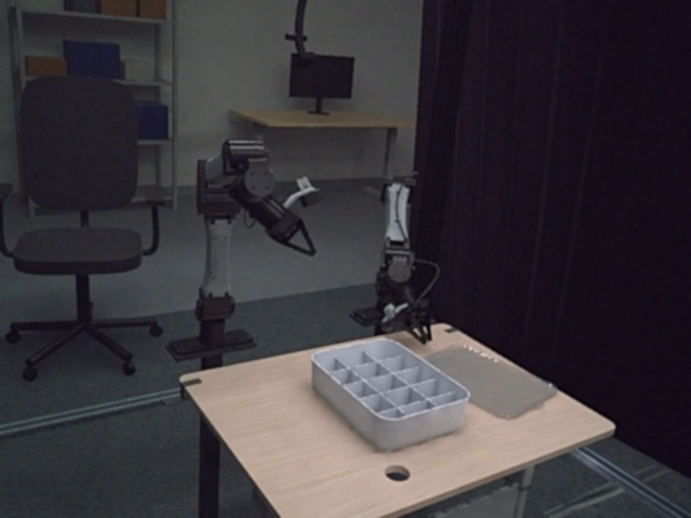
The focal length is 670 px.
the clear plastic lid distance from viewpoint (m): 1.58
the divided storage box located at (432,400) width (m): 0.34
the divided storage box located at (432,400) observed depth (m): 1.41
